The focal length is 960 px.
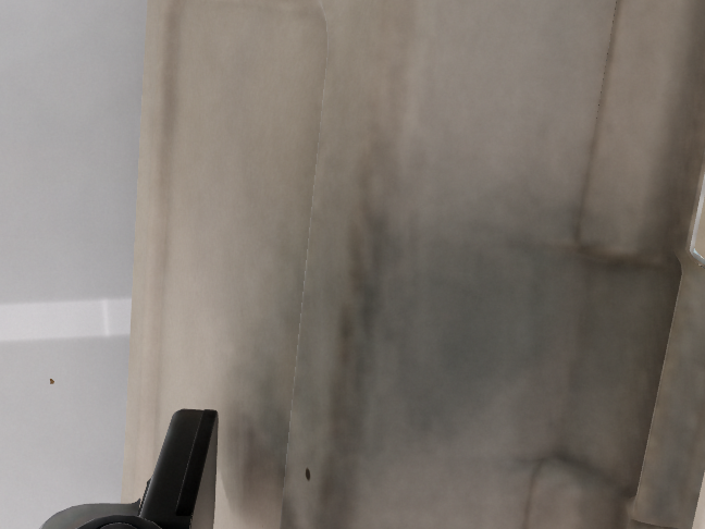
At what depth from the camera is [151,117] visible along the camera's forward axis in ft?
0.617

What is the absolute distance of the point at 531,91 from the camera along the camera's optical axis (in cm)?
10.5

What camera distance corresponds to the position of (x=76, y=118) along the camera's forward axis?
0.276 meters

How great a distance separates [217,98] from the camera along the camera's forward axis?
16.0 centimetres

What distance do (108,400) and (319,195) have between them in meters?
0.205

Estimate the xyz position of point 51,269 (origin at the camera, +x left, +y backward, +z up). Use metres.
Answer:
(0.091, -0.287, -0.001)

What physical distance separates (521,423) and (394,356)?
0.059 ft

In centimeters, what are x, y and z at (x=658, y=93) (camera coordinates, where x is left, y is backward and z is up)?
(-3.3, -10.3, 1.8)

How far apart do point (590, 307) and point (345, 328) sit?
2.8 centimetres

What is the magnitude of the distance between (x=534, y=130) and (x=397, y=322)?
2.6 cm

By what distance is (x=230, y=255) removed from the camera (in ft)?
0.511

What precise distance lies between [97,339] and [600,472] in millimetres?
210

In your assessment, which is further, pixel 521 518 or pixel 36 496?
pixel 36 496

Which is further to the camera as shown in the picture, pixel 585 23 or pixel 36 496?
pixel 36 496

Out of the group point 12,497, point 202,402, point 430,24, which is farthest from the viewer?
point 12,497

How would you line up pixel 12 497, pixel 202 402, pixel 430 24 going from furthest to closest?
pixel 12 497, pixel 202 402, pixel 430 24

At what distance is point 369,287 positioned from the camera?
109mm

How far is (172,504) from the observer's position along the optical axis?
120 millimetres

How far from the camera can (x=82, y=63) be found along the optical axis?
10.69 inches

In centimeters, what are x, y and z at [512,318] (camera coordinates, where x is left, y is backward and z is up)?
(-1.9, -11.2, -0.6)

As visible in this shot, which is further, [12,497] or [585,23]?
[12,497]

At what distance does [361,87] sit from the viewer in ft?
0.349
